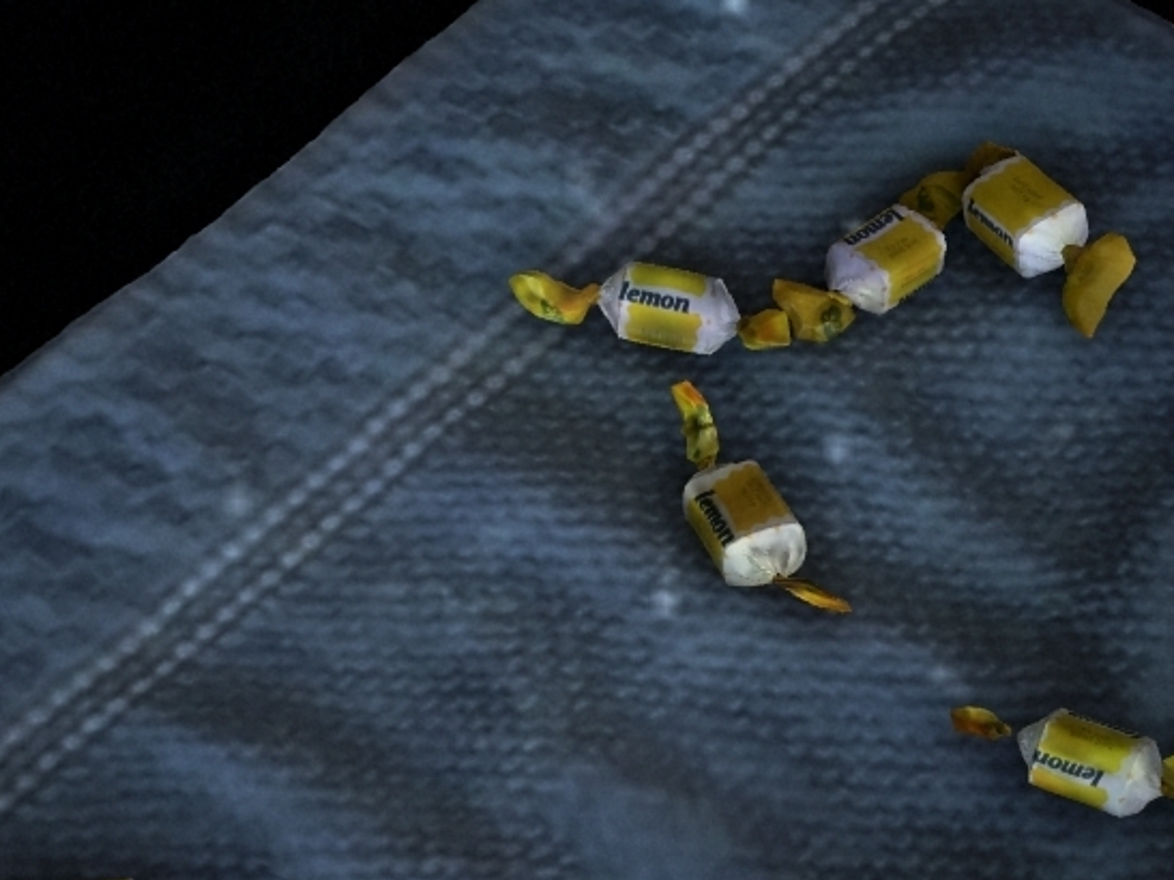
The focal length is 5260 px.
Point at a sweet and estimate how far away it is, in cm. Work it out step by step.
Position in the image: (893, 239)
Opposite edges: (862, 225), (910, 295)
Span in the image = √((910 - 862)² + (295 - 225)²) = 85 px
Real span ≈ 1.6 cm
Depth = focal length · real span / span in the image = 5260 · 1.6 / 85 = 99.0 cm
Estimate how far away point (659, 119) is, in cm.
100.5
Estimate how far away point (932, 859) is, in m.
0.90
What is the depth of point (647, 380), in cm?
96.4
